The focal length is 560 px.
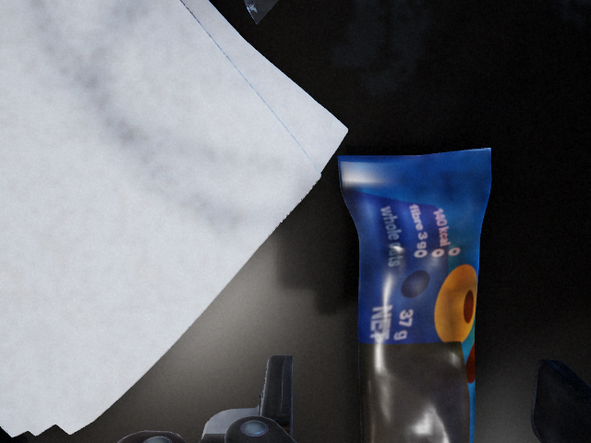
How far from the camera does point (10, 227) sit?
0.669 ft

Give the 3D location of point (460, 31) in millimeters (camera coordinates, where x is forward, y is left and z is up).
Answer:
(192, -56, 65)

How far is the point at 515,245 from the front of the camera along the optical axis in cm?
20.3

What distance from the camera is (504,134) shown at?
7.76 inches

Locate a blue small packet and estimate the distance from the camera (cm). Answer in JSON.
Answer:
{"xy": [433, 219], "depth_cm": 18.5}

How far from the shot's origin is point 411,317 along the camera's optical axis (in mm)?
191

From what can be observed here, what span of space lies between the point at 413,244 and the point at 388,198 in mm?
17

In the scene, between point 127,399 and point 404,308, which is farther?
point 127,399

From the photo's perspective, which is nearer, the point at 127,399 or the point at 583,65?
the point at 583,65

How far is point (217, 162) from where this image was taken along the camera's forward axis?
19.8 centimetres

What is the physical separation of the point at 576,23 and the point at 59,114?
18.1 centimetres

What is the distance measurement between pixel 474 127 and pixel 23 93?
15.8 centimetres

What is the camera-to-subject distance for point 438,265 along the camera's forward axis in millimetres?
187

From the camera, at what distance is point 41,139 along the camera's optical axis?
7.81 inches

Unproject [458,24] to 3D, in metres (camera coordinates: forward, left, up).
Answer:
(0.192, -0.056, 0.067)

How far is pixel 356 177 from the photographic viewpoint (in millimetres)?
190

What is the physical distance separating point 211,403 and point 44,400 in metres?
0.063
